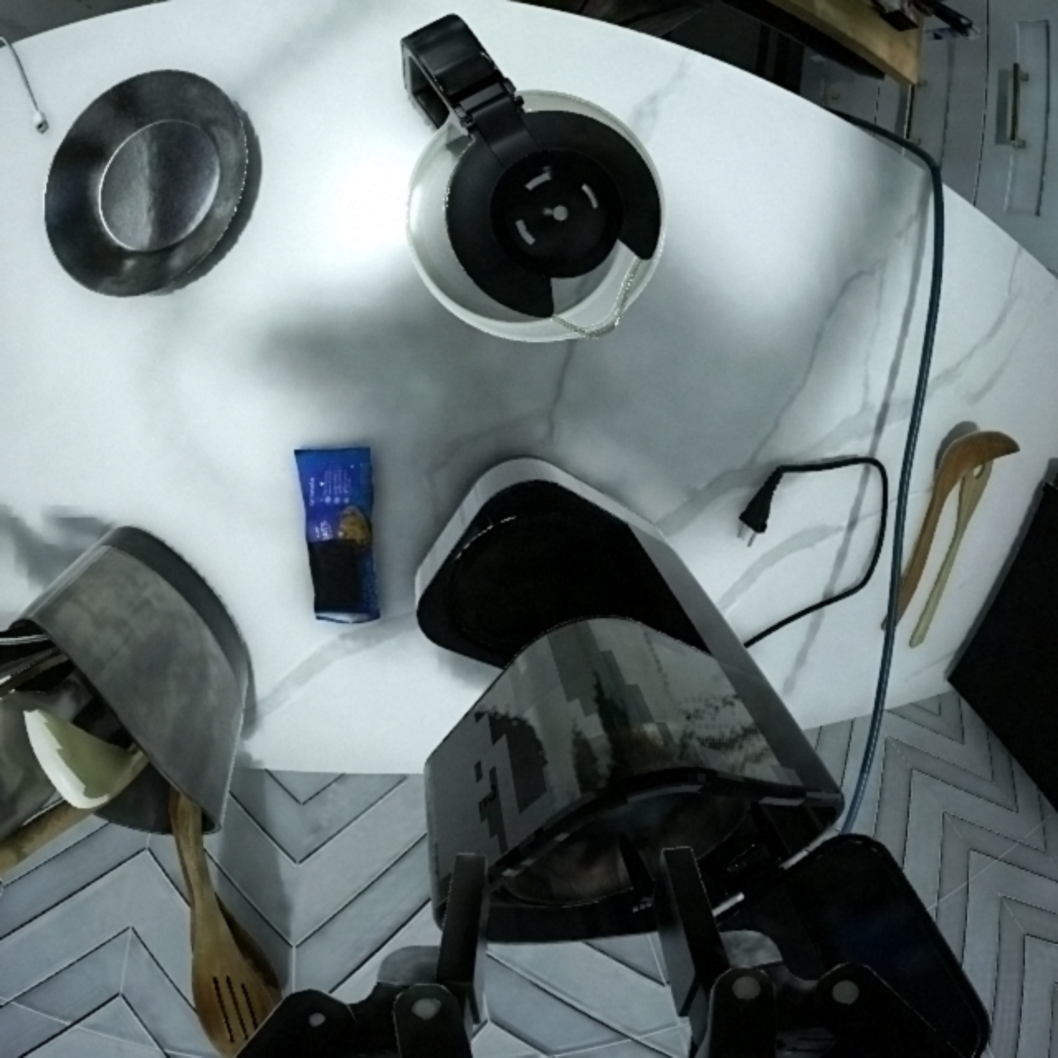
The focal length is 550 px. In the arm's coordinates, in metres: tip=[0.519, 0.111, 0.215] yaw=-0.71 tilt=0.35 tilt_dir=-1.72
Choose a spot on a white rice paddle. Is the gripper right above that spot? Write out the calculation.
White rice paddle: at (91, 761)
Where the gripper would land: (463, 448)
Error right in the picture: about -0.211 m
Error up in the picture: about -0.064 m
Picture right, in the arm's axes = (cos(yaw), sin(yaw)) = (cos(-0.71), sin(-0.71)) = (0.758, -0.652)
Picture up, in the arm's axes = (-sin(yaw), cos(yaw)) = (0.652, 0.758)
Move = error right * picture right + error up * picture up = -0.211 * (0.758, -0.652) + (-0.064) * (0.652, 0.758) = (-0.202, 0.089) m
Target = tip + move = (0.519, 0.111) + (-0.202, 0.089) = (0.317, 0.200) m
Distance to move = sqrt((-0.202)^2 + 0.089^2) = 0.221 m
Lined up (within 0.02 m)? 0.221 >= 0.02, so no
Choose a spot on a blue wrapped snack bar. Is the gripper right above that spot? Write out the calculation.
Blue wrapped snack bar: at (336, 513)
Where the gripper would land: (463, 448)
Error right in the picture: about -0.087 m
Error up in the picture: about -0.032 m
Picture right, in the arm's axes = (cos(yaw), sin(yaw)) = (cos(-0.71), sin(-0.71)) = (0.758, -0.652)
Picture up, in the arm's axes = (-sin(yaw), cos(yaw)) = (0.652, 0.758)
Move = error right * picture right + error up * picture up = -0.087 * (0.758, -0.652) + (-0.032) * (0.652, 0.758) = (-0.087, 0.032) m
Target = tip + move = (0.519, 0.111) + (-0.087, 0.032) = (0.432, 0.143) m
Distance to move = sqrt((-0.087)^2 + 0.032^2) = 0.093 m
Lined up (within 0.02 m)? 0.093 >= 0.02, so no
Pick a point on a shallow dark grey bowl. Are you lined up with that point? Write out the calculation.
Shallow dark grey bowl: at (113, 192)
Where the gripper would land: (463, 448)
Error right in the picture: about -0.210 m
Error up in the picture: about 0.197 m
Picture right, in the arm's axes = (cos(yaw), sin(yaw)) = (cos(-0.71), sin(-0.71)) = (0.758, -0.652)
Picture up, in the arm's axes = (-sin(yaw), cos(yaw)) = (0.652, 0.758)
Move = error right * picture right + error up * picture up = -0.210 * (0.758, -0.652) + 0.197 * (0.652, 0.758) = (-0.031, 0.286) m
Target = tip + move = (0.519, 0.111) + (-0.031, 0.286) = (0.488, 0.397) m
Distance to move = sqrt((-0.031)^2 + 0.286^2) = 0.288 m
Lined up (within 0.02 m)? 0.288 >= 0.02, so no
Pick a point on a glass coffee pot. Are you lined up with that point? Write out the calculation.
Glass coffee pot: at (554, 242)
Where the gripper would land: (463, 448)
Error right in the picture: about 0.035 m
Error up in the picture: about 0.130 m
Picture right, in the arm's axes = (cos(yaw), sin(yaw)) = (cos(-0.71), sin(-0.71)) = (0.758, -0.652)
Picture up, in the arm's axes = (-sin(yaw), cos(yaw)) = (0.652, 0.758)
Move = error right * picture right + error up * picture up = 0.035 * (0.758, -0.652) + 0.130 * (0.652, 0.758) = (0.111, 0.076) m
Target = tip + move = (0.519, 0.111) + (0.111, 0.076) = (0.630, 0.187) m
Distance to move = sqrt(0.111^2 + 0.076^2) = 0.135 m
Lined up (within 0.02 m)? 0.135 >= 0.02, so no
